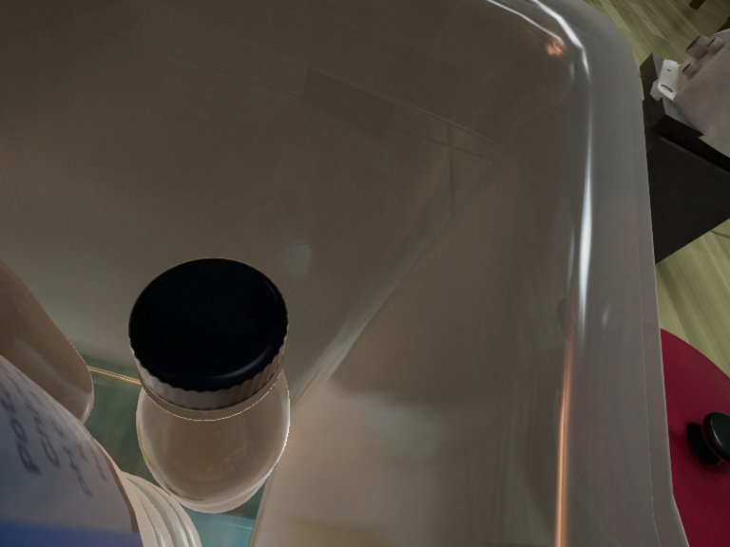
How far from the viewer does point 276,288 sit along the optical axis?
0.273 ft

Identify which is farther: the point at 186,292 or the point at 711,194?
the point at 711,194

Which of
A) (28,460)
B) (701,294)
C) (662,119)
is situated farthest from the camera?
(701,294)

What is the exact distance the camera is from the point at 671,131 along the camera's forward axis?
44.3cm

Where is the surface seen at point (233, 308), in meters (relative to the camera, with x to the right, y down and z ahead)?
(-0.027, 0.007, 0.077)

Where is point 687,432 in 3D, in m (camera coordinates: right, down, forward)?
(0.293, 0.144, 0.342)

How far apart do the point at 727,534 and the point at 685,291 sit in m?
0.415

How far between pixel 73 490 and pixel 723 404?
53.5 centimetres

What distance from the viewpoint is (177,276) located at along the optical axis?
0.255 ft

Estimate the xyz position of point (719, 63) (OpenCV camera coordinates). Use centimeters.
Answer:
(39.1, -23.3, 41.7)

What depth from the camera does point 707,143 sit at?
43.4cm

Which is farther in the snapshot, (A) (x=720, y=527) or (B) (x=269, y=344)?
(A) (x=720, y=527)

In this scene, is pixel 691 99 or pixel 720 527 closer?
pixel 720 527

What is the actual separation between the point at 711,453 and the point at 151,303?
453 mm

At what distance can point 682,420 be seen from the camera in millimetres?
350

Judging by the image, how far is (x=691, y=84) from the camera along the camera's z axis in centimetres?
43.9

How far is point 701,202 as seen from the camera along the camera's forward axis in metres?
0.476

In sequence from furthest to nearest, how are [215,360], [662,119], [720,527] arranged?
[662,119] > [720,527] > [215,360]

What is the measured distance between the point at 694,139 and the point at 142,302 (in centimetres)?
58.6

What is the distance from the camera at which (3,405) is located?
0.083ft

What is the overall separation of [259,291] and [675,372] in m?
0.467

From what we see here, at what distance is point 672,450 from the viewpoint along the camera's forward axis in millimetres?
329
